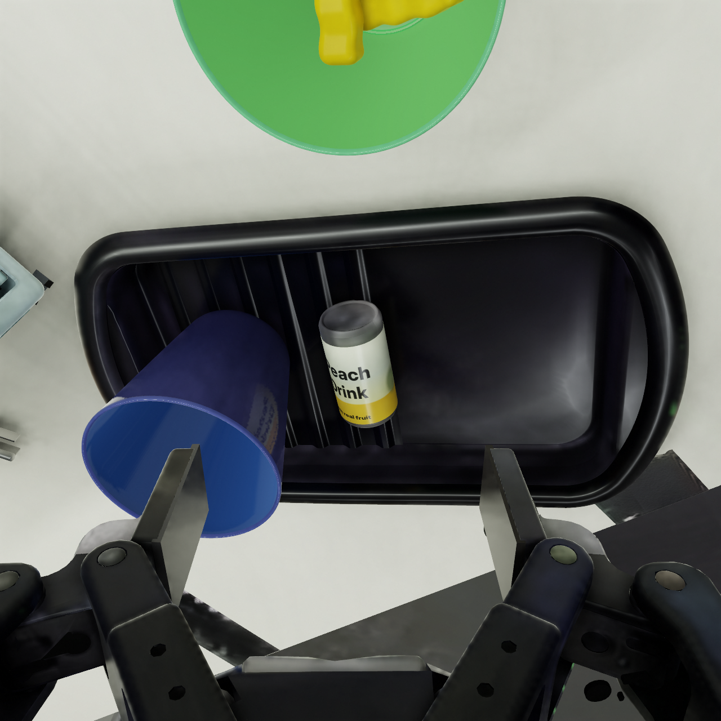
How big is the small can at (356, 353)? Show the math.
Physical size ≈ 5.8 cm
Edges: (345, 300), (372, 426)
Size in the image = √((372 − 345)² + (426 − 300)²) = 129 px
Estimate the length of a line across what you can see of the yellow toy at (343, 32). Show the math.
Physical size ≈ 1.3 cm
Edges: (320, 32), (362, 32)
Size in the image = 362 − 320 = 42 px
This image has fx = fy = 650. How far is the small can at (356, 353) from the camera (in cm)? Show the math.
Depth = focal length × physical size / size in the image = 650 × 5.8 / 129 = 29.2 cm
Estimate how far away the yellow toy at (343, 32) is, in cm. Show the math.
Depth = focal length × physical size / size in the image = 650 × 1.3 / 42 = 20.1 cm
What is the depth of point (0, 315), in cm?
25.3
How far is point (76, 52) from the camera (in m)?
0.244
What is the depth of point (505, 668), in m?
0.099
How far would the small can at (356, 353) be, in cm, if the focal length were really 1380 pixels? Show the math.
Depth = focal length × physical size / size in the image = 1380 × 5.8 / 129 = 62.0 cm
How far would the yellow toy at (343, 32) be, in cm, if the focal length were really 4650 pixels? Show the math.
Depth = focal length × physical size / size in the image = 4650 × 1.3 / 42 = 143.9 cm
